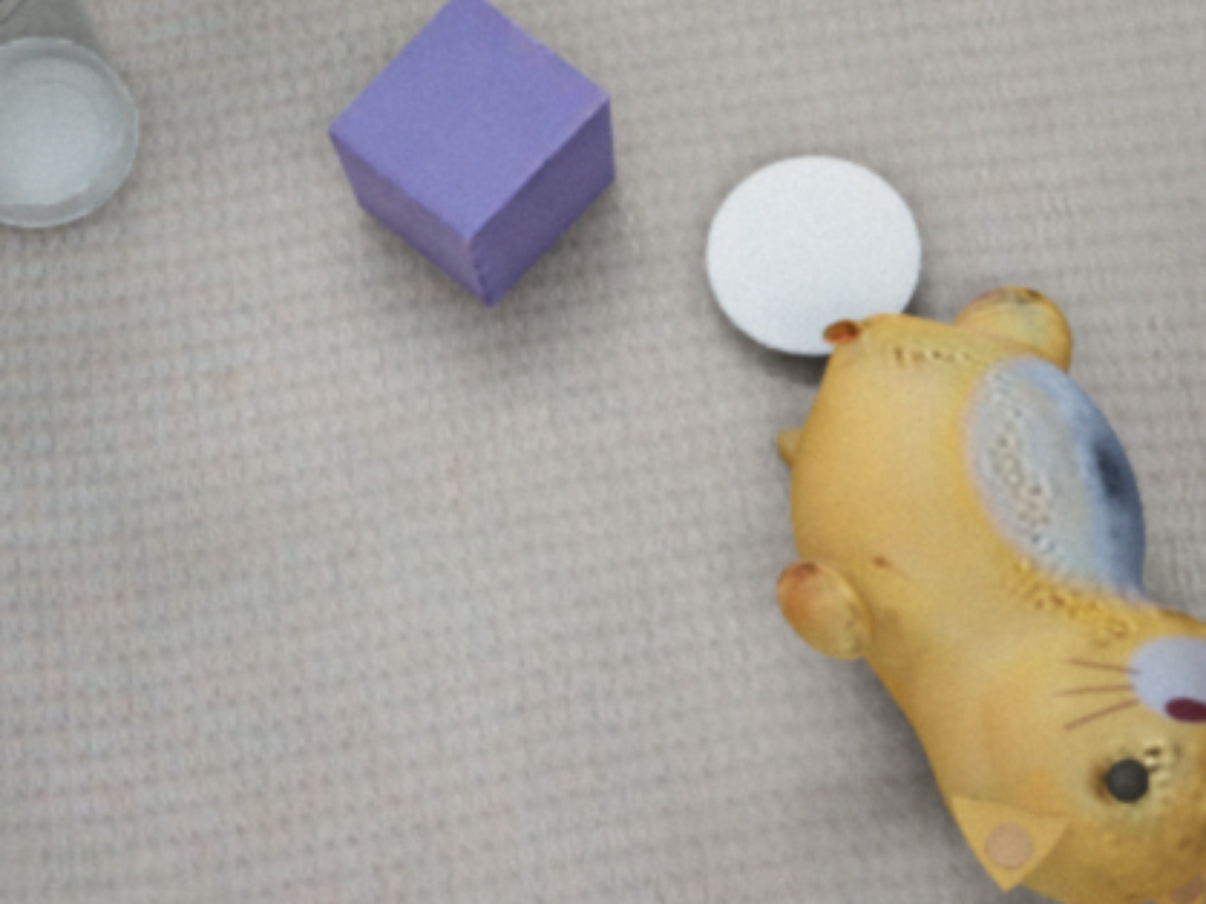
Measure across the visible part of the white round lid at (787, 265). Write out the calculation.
True span: about 7.7 cm
Endpoints: (720, 305), (902, 198)
Span in the image = sqrt((902 - 720)^2 + (305 - 198)^2) = 211 px
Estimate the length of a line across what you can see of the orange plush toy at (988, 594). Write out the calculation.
True span: about 20.5 cm
Endpoints: (851, 319), (1143, 903)
Span in the image = sqrt((1143 - 851)^2 + (903 - 319)^2) = 653 px
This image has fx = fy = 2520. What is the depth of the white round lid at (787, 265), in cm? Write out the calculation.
Depth = focal length * true span / span in the image = 2520 * 7.7 / 211 = 92.0 cm
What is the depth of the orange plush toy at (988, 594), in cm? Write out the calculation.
Depth = focal length * true span / span in the image = 2520 * 20.5 / 653 = 79.1 cm
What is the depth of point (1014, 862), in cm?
77.0
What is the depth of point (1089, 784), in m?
0.769
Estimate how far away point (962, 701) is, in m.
0.795
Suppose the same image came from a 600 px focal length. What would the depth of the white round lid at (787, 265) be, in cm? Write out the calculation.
Depth = focal length * true span / span in the image = 600 * 7.7 / 211 = 21.9 cm
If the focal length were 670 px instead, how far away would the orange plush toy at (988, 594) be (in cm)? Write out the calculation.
Depth = focal length * true span / span in the image = 670 * 20.5 / 653 = 21.0 cm
